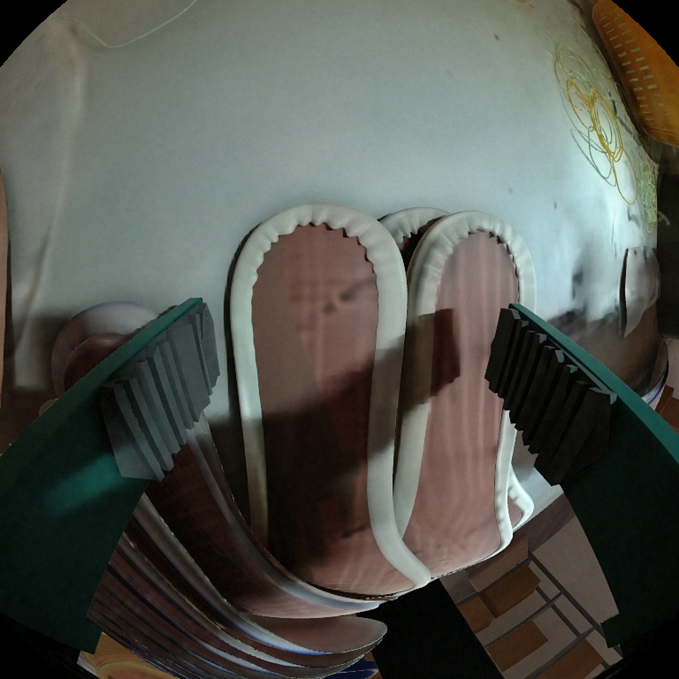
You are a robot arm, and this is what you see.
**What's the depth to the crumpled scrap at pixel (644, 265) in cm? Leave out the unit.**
15.4

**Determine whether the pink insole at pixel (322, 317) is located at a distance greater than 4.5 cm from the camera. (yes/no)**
Yes.

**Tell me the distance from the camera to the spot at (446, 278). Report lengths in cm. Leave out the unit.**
9.2

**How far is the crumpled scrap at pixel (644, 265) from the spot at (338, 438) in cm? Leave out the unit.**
28.4

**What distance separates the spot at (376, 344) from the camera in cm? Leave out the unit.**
9.1

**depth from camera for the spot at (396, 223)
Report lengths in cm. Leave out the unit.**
9.4

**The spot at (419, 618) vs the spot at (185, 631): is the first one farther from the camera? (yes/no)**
Yes.

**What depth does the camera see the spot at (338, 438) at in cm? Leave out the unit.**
9.4

